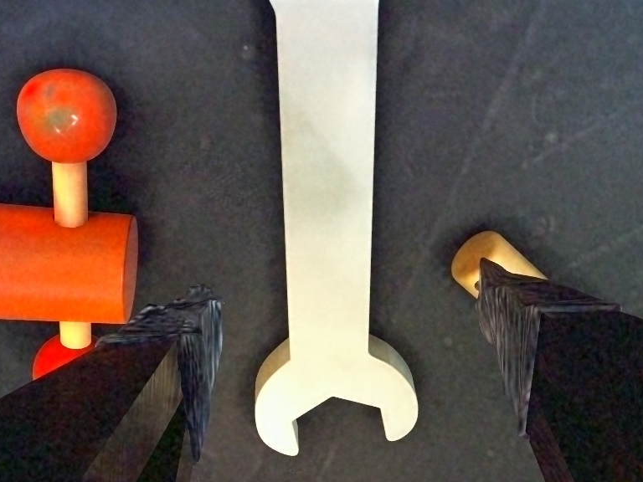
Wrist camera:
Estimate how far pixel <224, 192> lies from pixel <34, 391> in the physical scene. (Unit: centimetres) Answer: about 10.1 cm
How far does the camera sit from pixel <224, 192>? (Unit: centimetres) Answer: about 19.7 cm
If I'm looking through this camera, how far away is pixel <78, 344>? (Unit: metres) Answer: about 0.196 m
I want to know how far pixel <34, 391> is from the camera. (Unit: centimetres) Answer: about 10.1 cm
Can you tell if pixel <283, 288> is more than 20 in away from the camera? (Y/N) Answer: N
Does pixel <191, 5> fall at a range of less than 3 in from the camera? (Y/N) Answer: N
